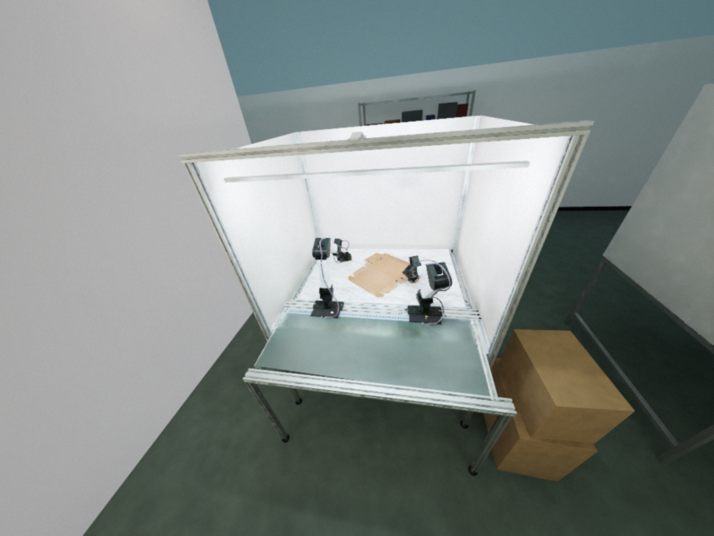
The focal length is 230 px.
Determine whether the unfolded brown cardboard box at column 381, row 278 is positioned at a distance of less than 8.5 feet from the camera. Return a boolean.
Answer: true
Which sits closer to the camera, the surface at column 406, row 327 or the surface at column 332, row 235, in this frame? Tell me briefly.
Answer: It's the surface at column 406, row 327.
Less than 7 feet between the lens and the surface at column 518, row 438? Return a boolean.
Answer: true
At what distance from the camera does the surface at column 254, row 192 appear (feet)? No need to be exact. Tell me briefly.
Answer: It's roughly 4 feet from the lens.
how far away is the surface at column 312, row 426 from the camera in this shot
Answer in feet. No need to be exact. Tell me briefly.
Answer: 5 feet or so.
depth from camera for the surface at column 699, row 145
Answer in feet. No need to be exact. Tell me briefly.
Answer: About 4 feet.
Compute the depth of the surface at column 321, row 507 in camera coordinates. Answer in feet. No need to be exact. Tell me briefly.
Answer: 4 feet or so.
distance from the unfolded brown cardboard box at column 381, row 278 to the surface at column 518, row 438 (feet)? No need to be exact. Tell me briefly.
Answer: approx 4 feet
